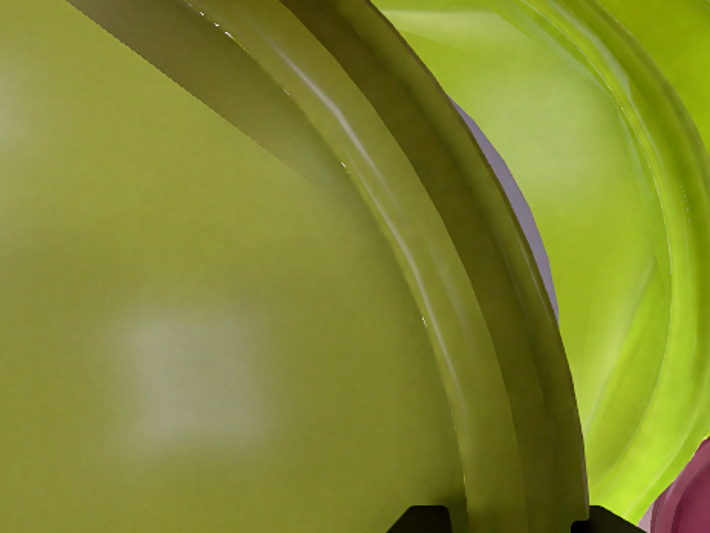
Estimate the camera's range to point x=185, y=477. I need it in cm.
12.2 cm.
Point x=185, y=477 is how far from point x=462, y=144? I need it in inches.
2.2 in.
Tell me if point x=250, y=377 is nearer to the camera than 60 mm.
No.
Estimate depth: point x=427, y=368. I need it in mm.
102 mm.
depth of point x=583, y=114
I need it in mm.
185 mm.
